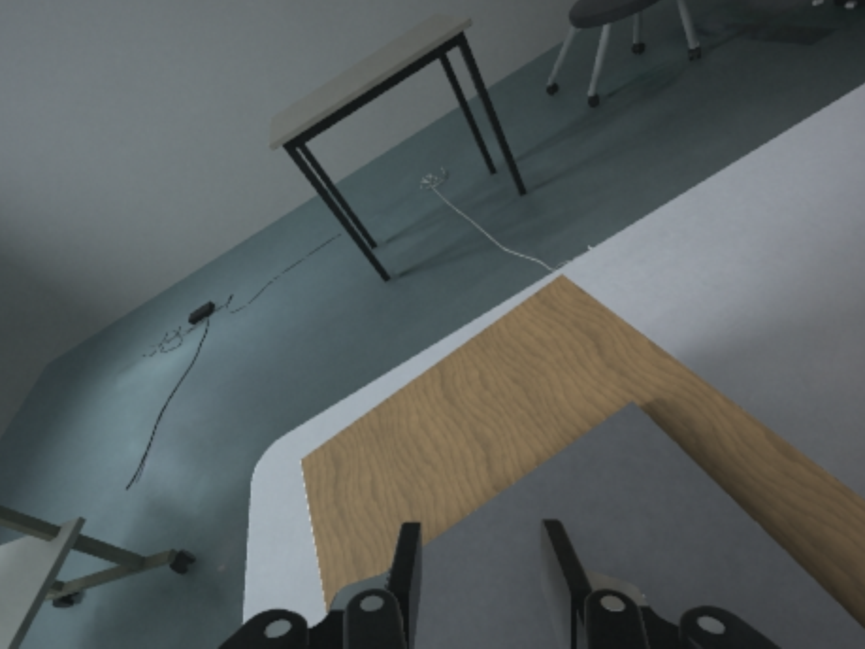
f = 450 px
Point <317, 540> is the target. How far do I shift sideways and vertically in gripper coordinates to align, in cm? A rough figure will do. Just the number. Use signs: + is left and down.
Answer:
(8, 5)
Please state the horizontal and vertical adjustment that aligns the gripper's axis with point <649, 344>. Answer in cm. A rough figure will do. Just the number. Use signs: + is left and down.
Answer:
(-9, -6)
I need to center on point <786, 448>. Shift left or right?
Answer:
right
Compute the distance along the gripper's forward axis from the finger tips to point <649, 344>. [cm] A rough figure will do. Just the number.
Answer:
8
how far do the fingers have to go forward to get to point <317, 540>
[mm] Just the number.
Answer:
85
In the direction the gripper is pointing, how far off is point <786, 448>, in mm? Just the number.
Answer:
25
